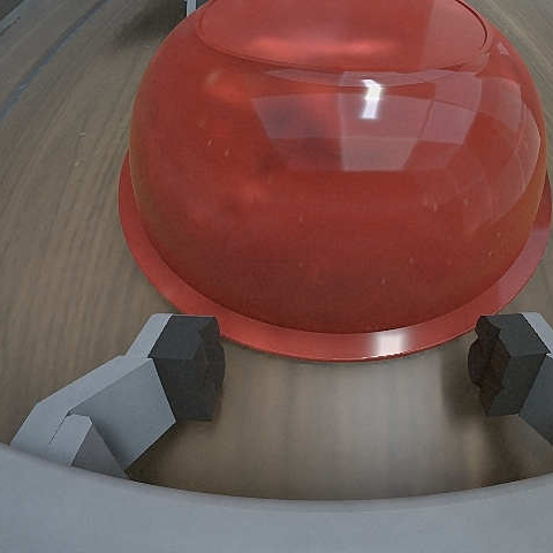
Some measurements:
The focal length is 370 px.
Image up/down needed from the tool axis for the spot at pixel [183, 258]: up
the spot at pixel [183, 258] lateral displacement from the fingertips (meters; count right as positive): -0.042
the spot at pixel [407, 54] fingertip range (meters): 0.065
the spot at pixel [183, 258] depth along approach from the gripper tips (meters): 0.014
